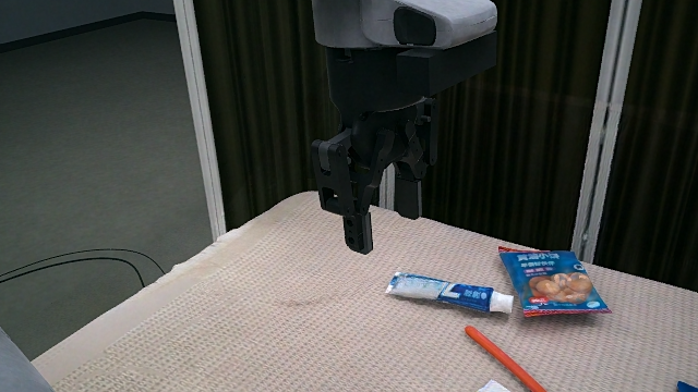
Q1. Say whether the spot at pixel (x=651, y=249) is located less than 800 mm from the camera that shot this. True or false?
A1. false

Q2. camera to the blue snack bag at (x=546, y=274) distance pls
In millimetres, please.
A2. It's about 913 mm away.

Q3. How far is the spot at pixel (x=633, y=220) beyond the spot at pixel (x=274, y=376) as seen from the camera? In millimetres, please.
A3. The gap is 514 mm.

Q4. Estimate depth: the spot at pixel (x=537, y=16). In millimetres, please.
A4. That's 1158 mm.

Q5. Camera-to-spot at pixel (x=328, y=178) range? In millimetres, please.
A5. It's about 445 mm away.

Q6. How far is the spot at pixel (x=267, y=237) located from the blue snack bag at (x=546, y=274)? In millimetres, please.
A6. Estimated: 493 mm.

Q7. Is the spot at pixel (x=264, y=95) farther from the camera than the spot at pixel (x=267, y=237), or is it the other way around?
A7. I think the spot at pixel (x=264, y=95).

Q8. Straight-line distance, the spot at pixel (x=633, y=220) to the spot at pixel (x=651, y=249)? In millimetres, please.
A8. About 89 mm, straight-line.

